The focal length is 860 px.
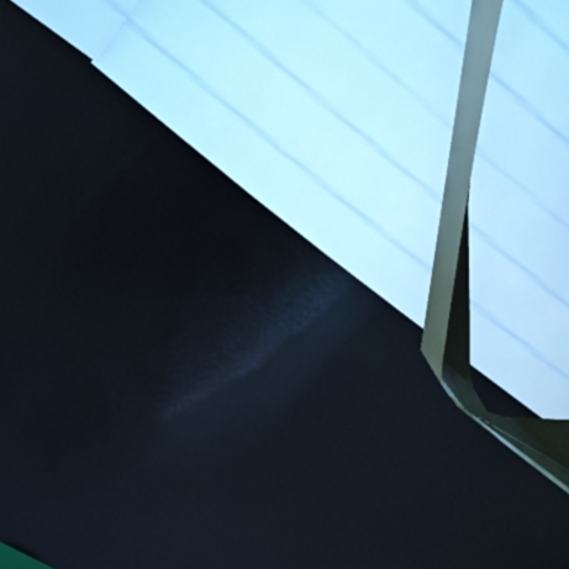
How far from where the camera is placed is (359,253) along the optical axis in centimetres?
10.5

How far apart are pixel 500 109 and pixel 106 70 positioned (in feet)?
0.150

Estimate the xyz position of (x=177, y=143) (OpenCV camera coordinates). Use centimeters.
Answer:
(-1.7, -2.3, 14.0)

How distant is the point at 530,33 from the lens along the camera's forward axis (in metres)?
0.093

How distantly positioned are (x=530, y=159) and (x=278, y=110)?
3.0cm

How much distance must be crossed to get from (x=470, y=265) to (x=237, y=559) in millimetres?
96

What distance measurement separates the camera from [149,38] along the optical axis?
0.098m

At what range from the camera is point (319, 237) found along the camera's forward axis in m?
0.105

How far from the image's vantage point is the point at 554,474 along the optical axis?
22mm

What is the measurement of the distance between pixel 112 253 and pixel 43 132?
0.076ft

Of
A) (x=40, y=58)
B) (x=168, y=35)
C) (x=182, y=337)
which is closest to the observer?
(x=168, y=35)

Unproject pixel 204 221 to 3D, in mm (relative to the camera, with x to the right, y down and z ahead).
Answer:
(-13, -11, 146)

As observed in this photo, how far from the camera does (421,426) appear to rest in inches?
6.36

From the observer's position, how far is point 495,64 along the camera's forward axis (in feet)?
0.311

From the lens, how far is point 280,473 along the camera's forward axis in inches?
6.57

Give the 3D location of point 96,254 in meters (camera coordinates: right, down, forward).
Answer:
(-0.032, -0.005, 0.149)

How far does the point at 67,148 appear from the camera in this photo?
0.463 feet

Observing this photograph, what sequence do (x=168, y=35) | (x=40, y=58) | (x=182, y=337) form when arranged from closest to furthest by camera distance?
(x=168, y=35)
(x=40, y=58)
(x=182, y=337)

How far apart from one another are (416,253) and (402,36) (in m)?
0.026

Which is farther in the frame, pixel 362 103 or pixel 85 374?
pixel 85 374

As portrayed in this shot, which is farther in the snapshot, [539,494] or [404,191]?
[539,494]
